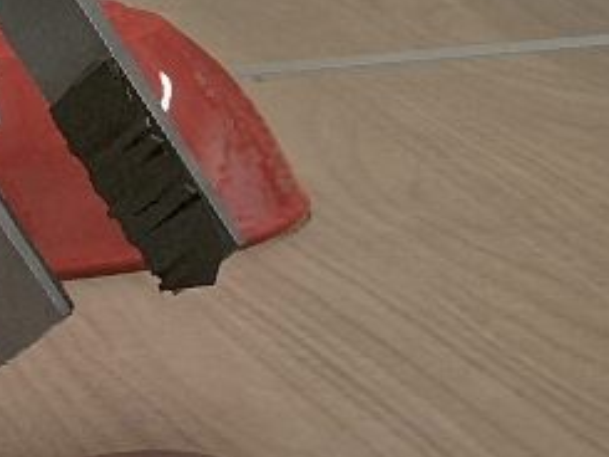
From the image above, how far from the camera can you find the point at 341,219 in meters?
1.372

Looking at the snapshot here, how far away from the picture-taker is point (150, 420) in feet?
3.794

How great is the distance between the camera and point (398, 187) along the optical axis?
55.59 inches

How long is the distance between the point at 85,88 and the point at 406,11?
0.638m

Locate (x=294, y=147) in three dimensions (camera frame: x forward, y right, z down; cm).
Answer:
(147.9, -0.3, -2.3)

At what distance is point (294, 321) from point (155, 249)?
172 mm

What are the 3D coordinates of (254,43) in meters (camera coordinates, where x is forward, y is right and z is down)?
(1.664, -0.016, -0.060)

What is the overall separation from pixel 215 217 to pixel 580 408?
115 millimetres

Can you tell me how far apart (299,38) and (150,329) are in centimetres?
42.9

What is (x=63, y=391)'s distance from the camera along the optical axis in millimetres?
1190

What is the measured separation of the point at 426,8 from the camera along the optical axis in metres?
1.716

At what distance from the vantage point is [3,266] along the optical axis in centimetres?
101.8

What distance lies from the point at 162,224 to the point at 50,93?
3.8cm

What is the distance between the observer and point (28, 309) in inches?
40.06

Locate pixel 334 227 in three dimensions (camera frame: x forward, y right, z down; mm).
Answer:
(1362, 8, 0)

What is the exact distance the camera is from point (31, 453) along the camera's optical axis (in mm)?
1132

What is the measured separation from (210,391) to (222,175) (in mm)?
167

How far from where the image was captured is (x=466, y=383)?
1177 mm
